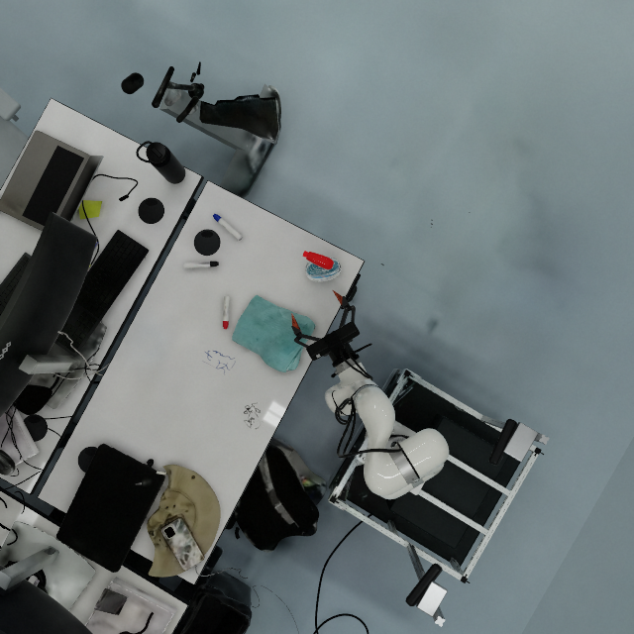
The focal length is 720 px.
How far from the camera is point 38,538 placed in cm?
243.4

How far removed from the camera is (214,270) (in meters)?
2.428

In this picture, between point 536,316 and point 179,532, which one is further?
point 536,316

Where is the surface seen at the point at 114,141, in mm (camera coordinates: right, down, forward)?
(-698, -606, 2464)

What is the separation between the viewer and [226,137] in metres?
3.091

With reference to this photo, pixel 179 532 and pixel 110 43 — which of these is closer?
pixel 179 532

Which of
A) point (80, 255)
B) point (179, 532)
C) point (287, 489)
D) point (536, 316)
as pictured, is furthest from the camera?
point (536, 316)

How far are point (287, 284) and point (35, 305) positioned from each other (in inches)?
31.69

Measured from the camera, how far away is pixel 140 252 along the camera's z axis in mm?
2412

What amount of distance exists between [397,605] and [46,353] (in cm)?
185.1

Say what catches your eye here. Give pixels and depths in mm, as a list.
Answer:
- beige hat (199, 498): 2374 mm
- black monitor (25, 323): 2013 mm
- black round disc (149, 210): 2440 mm
- silver laptop (41, 190): 2450 mm
- black laptop sleeve (109, 504): 2333 mm

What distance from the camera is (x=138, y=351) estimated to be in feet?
7.942

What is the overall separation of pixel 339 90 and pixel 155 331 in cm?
150.2

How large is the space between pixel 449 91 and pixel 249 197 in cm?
102.1

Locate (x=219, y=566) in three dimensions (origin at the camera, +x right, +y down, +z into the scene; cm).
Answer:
(-42.6, 108.7, 312.2)

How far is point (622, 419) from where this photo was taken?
3.096 metres

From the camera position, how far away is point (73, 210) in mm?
2274

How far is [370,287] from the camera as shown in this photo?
317.9 centimetres
